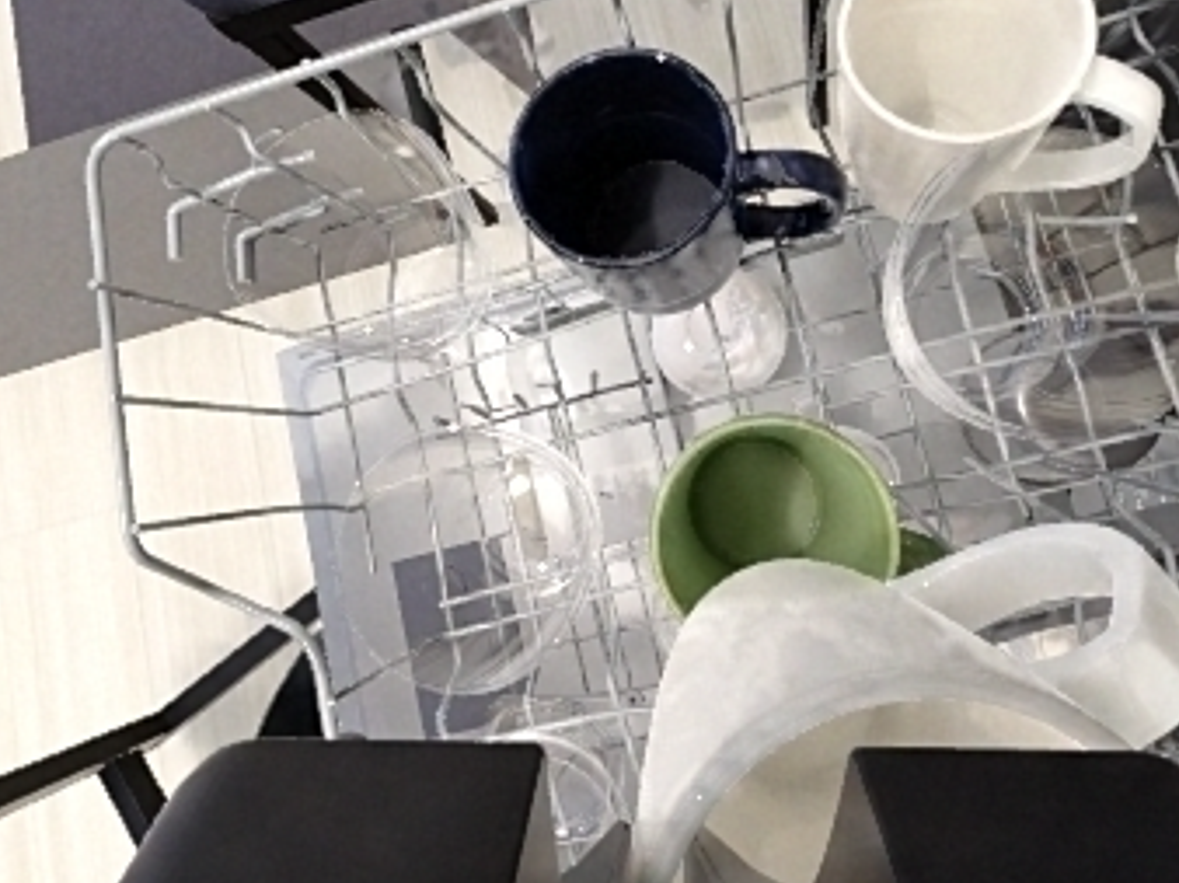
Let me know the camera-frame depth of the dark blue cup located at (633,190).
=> Approximately 40.6 centimeters.
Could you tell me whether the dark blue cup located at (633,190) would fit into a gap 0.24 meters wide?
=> Yes
